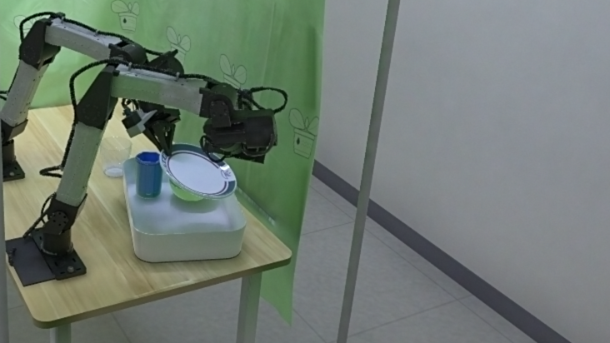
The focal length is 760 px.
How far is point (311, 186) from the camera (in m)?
3.620
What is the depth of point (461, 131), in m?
2.852
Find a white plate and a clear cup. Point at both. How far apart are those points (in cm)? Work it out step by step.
White plate: pixel (200, 183), depth: about 171.3 cm
Clear cup: pixel (112, 156), depth: about 199.6 cm
Offset in the image plane: about 23.2 cm
Depth offset = 199.6 - 171.3 = 28.3 cm
Straight-line distance = sqrt(offset in the image plane^2 + depth offset^2) = sqrt(23.2^2 + 28.3^2) = 36.6 cm
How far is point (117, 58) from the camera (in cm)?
154.1
